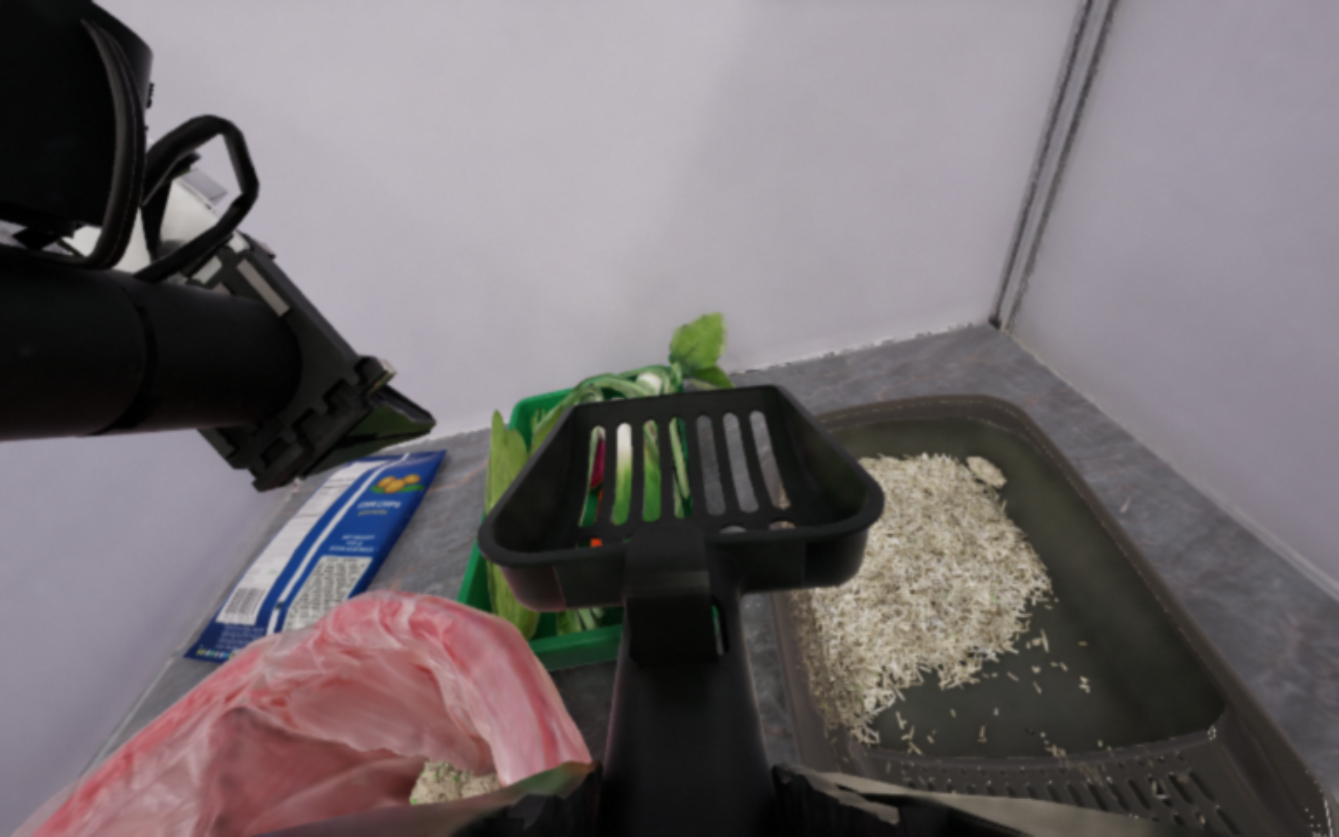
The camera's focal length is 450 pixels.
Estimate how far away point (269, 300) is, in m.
0.195
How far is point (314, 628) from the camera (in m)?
0.252
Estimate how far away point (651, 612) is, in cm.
6.5
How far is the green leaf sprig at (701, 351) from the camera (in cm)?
60.3
